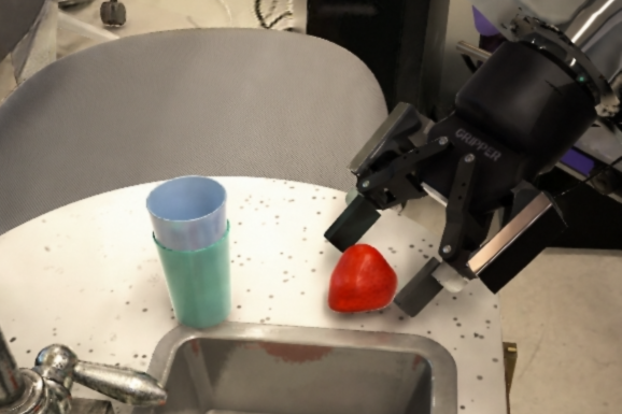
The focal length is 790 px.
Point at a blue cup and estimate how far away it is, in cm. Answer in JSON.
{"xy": [183, 199], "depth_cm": 49.4}
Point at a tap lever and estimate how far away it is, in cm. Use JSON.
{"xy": [92, 374], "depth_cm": 43.5}
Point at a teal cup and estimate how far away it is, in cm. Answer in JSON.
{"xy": [191, 293], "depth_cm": 48.6}
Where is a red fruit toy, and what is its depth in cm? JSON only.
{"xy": [367, 287], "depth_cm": 49.0}
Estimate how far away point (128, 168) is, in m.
0.81
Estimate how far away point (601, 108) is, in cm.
48.4
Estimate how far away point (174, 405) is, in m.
0.49
